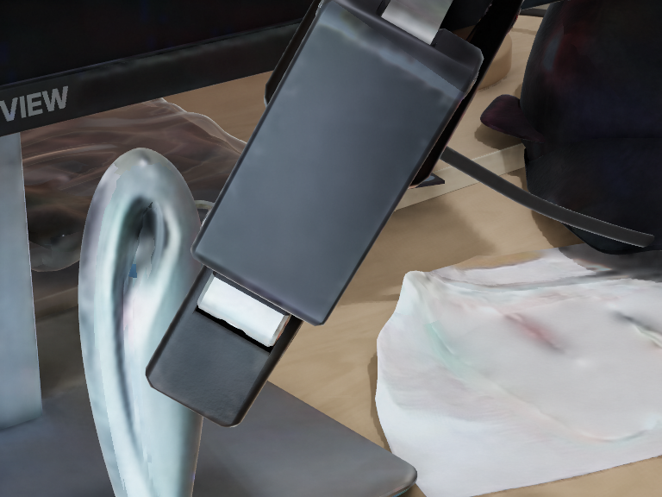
Query: the dark cord at pixel (621, 236) or point (51, 86) nearer to camera
Result: Point (51, 86), it seems.
Query: camera to point (346, 75) longer than camera to point (440, 144)?
Result: no
Query: Of point (658, 446) and point (302, 209), which lies nearer to the camera?
Result: It looks like point (302, 209) is nearer.
Query: Length of the straight line joining the dark cord at pixel (621, 236) and point (334, 483)?
Result: Estimated: 21.8 cm.
Query: Need depth of point (171, 471) from the camera.
Result: Roughly 40.7 cm.
Query: I'm checking: point (334, 483) further than 50 cm from the camera?
Result: yes
Query: Using depth, how far is point (346, 75) from point (440, 144)?
Result: They're about 4.8 cm apart.
